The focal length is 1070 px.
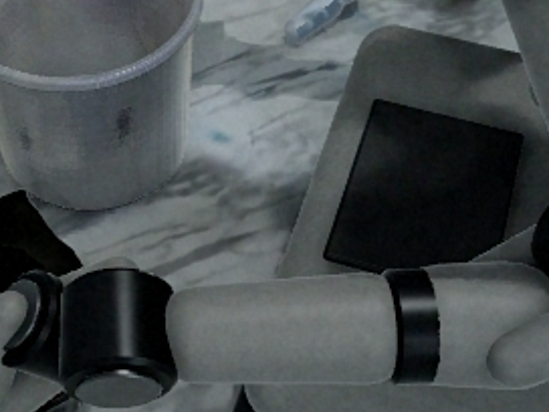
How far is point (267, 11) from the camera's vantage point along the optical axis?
1.431 metres

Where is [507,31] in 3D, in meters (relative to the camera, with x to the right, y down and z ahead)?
(0.307, -0.231, 1.424)

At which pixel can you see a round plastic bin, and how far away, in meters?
(107,49), 1.318 meters

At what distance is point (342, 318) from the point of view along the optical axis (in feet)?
1.893

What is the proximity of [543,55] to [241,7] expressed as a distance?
0.955 meters

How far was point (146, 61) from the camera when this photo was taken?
1.036 metres

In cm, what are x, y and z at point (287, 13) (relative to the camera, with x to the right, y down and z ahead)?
(1.8, -25.9, 143.0)

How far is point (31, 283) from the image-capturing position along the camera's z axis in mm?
611

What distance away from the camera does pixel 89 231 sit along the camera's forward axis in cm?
120.7

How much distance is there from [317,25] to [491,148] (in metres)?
0.422

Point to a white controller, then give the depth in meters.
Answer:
(303, 25), 1.371 meters

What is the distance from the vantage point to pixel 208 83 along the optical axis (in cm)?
134.8

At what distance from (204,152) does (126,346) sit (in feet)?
2.428

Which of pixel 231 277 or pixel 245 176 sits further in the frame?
pixel 245 176

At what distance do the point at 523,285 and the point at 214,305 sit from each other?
0.168 meters

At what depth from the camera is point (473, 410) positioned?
881 mm

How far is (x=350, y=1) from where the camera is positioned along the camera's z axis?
140.9cm
